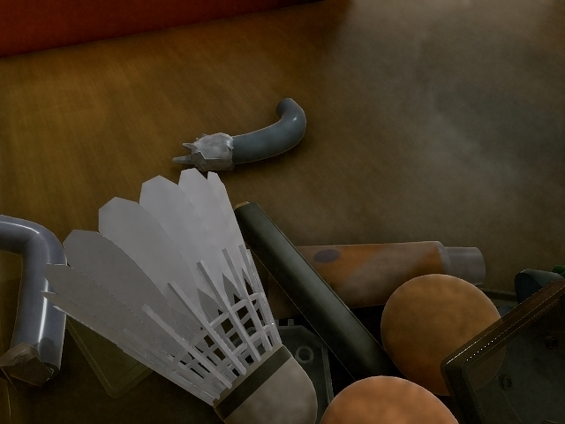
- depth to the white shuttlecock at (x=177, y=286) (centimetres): 9.7
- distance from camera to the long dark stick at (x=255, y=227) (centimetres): 15.0
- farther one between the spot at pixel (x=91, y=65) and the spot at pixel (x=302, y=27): spot at pixel (x=302, y=27)
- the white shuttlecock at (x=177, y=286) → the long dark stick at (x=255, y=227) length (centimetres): 5.7
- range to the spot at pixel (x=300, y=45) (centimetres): 30.6
